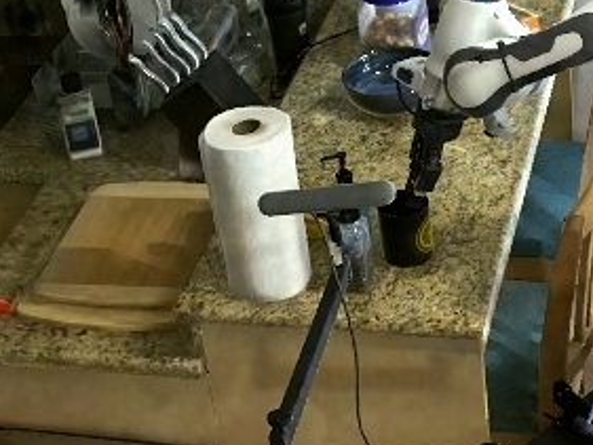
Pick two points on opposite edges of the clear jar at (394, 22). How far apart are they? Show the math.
Real size ≈ 13.7 cm
Opposite edges: (358, 26), (428, 19)
Size in the image = sqrt((428 - 358)^2 + (26 - 19)^2) = 70 px
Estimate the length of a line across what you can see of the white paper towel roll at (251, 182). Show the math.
Real size ≈ 30.9 cm
Opposite edges: (241, 107), (268, 301)
Size in the image = sqrt((268 - 241)^2 + (301 - 107)^2) = 196 px
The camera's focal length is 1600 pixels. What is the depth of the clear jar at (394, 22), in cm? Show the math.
Depth = focal length * real size / size in the image = 1600 * 13.7 / 70 = 313.1 cm
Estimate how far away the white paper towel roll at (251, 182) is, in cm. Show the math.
Depth = focal length * real size / size in the image = 1600 * 30.9 / 196 = 252.2 cm
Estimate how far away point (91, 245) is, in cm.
291.8
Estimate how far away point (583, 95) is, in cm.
348.7
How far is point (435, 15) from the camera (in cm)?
326.5
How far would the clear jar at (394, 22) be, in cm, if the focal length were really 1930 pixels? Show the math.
Depth = focal length * real size / size in the image = 1930 * 13.7 / 70 = 377.7 cm
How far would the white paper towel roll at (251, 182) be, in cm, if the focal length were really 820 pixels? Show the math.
Depth = focal length * real size / size in the image = 820 * 30.9 / 196 = 129.3 cm
